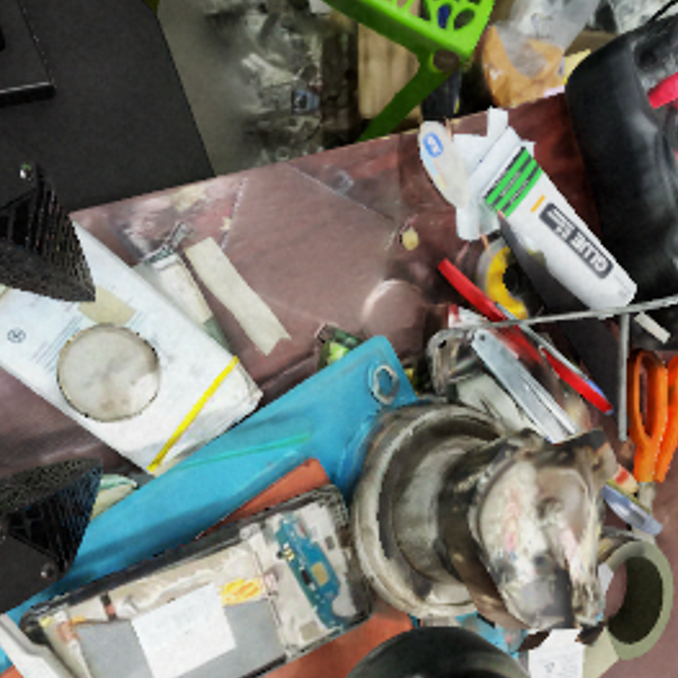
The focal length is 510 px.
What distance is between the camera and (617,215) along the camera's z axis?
34.8cm

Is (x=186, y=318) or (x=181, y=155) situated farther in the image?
(x=181, y=155)

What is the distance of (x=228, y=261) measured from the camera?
0.257 metres

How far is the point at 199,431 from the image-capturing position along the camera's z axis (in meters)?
0.231

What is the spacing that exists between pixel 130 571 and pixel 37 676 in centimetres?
4.8

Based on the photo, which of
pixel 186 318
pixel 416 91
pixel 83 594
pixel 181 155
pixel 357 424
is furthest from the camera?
pixel 416 91

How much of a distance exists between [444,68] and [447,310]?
611mm

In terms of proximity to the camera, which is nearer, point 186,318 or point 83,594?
point 83,594

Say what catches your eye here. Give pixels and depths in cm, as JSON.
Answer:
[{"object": "tape roll", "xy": [640, 630], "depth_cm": 33.5}, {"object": "opened phone", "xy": [186, 635], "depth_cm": 19.3}, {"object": "orange scissors", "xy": [653, 436], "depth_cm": 36.3}, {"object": "multimeter", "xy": [643, 176], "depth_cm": 32.9}, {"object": "silver round container", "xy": [106, 362], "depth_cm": 19.8}]

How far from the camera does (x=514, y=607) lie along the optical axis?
0.187m

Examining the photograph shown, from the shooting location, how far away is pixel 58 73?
696mm

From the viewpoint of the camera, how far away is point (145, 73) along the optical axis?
0.743 metres

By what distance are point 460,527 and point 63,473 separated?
5.89 inches

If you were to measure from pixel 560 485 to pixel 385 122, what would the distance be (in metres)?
0.825

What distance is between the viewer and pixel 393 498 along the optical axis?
0.235 meters

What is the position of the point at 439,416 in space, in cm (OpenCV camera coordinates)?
(4.8, 4.1, 25.2)

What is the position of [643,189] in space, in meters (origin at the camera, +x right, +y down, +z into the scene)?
(0.173, -0.080, 0.331)

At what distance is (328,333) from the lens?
10.72 inches
